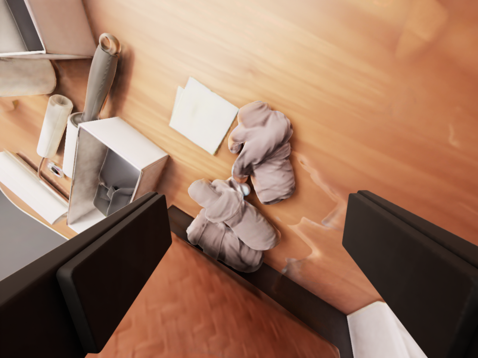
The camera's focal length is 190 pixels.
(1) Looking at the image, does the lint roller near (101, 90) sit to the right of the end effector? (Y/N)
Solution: N
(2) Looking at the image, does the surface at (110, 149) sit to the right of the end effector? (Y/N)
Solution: N
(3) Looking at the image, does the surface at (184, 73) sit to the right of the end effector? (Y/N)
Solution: N
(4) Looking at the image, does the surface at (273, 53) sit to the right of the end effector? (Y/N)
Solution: Y
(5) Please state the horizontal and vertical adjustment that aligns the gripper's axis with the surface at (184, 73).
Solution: Go 76 millimeters to the left and 91 millimeters up.
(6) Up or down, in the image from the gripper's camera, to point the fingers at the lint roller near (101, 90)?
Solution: Go up.
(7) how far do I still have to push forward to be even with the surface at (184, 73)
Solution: 162 millimeters from the fingertips.
